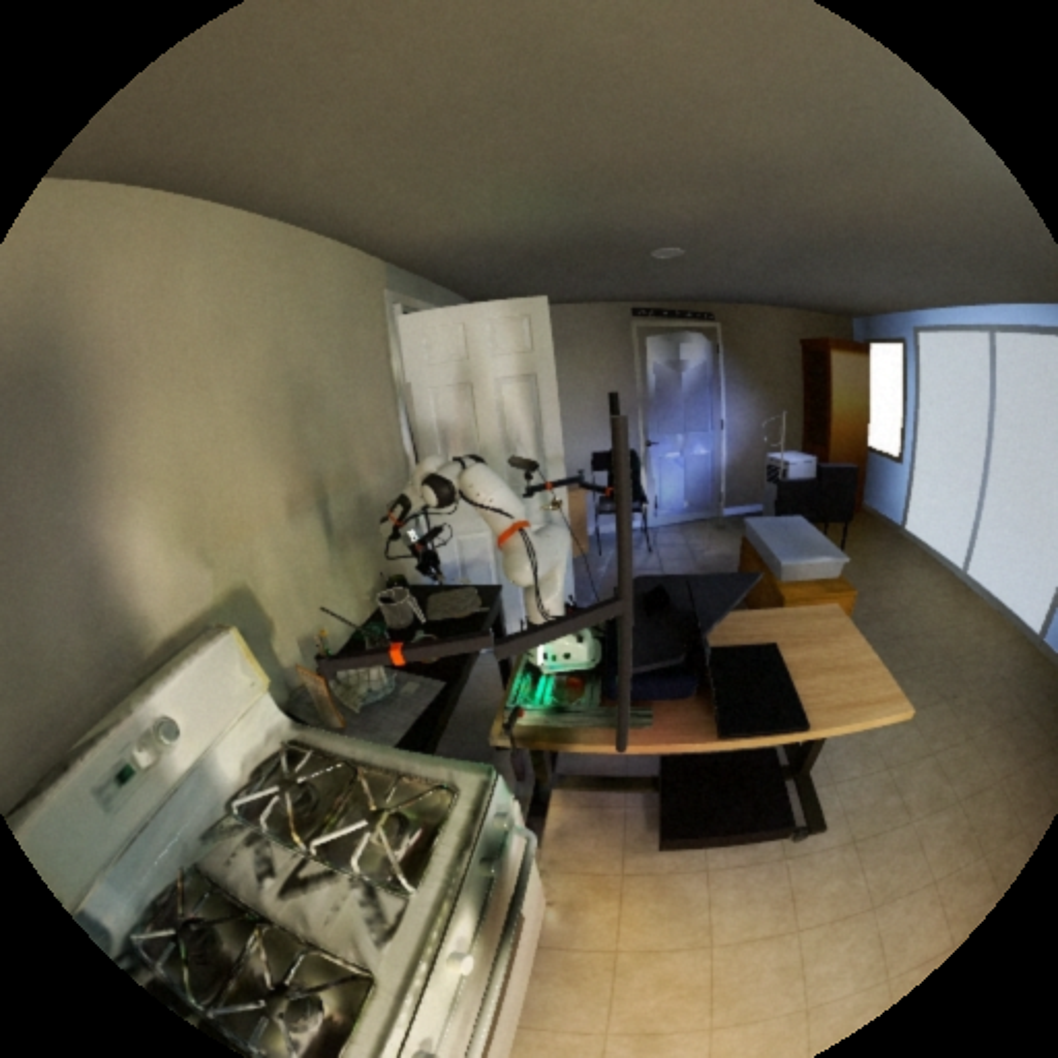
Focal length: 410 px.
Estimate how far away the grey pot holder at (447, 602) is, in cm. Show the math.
Physical size ≈ 20.9 cm
Opposite edges: (428, 608), (479, 598)
Size in the image = √((479 - 428)² + (608 - 598)²) = 52 px
Depth = focal length × physical size / size in the image = 410 × 20.9 / 52 = 164.8 cm
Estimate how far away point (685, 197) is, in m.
1.171
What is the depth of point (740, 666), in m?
1.055
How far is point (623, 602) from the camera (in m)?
0.710
